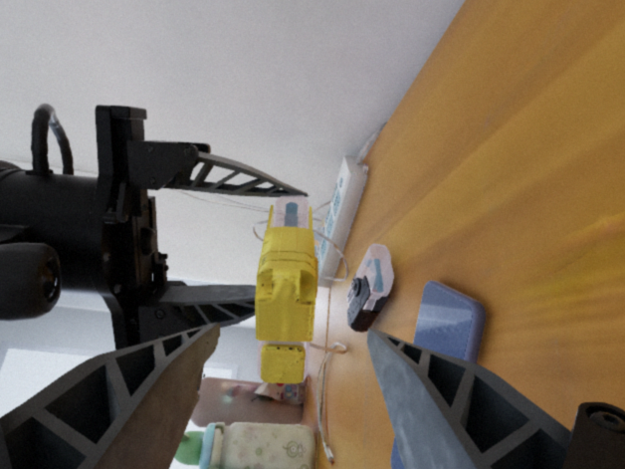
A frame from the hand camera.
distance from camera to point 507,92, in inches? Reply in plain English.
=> 9.8 inches.
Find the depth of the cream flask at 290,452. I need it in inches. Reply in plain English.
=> 22.0 inches or so.
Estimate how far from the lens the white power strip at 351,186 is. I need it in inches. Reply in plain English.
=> It's about 21.2 inches away.
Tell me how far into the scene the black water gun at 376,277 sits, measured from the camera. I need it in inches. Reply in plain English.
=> Looks like 14.5 inches.
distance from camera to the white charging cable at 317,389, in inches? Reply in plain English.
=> 22.9 inches or so.
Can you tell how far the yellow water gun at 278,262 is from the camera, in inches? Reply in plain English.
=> Estimated at 5.7 inches.
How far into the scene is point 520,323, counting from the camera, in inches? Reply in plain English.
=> 8.1 inches.
